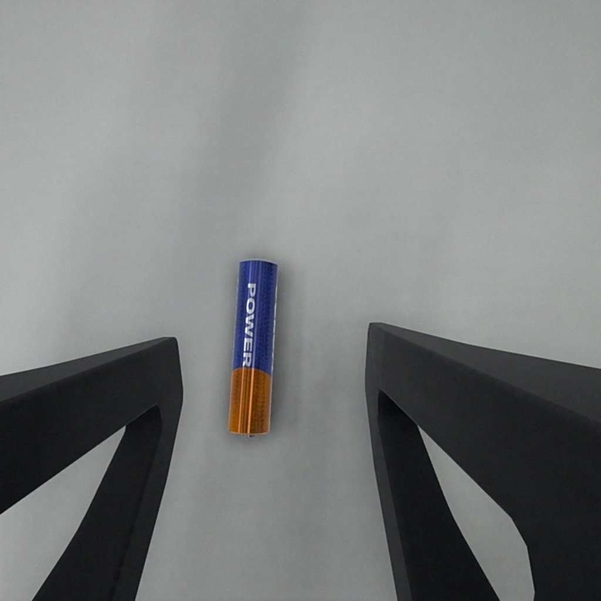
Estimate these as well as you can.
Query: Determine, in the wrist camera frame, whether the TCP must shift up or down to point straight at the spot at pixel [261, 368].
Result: Go down.
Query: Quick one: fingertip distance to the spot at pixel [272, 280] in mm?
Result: Looks like 32 mm.
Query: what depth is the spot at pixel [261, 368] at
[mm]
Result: Maybe 116 mm.
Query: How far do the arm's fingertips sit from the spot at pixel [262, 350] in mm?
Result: The spot at pixel [262, 350] is 24 mm away.
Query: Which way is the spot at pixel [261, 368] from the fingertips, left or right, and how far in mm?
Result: My estimate is 4 mm to the left.
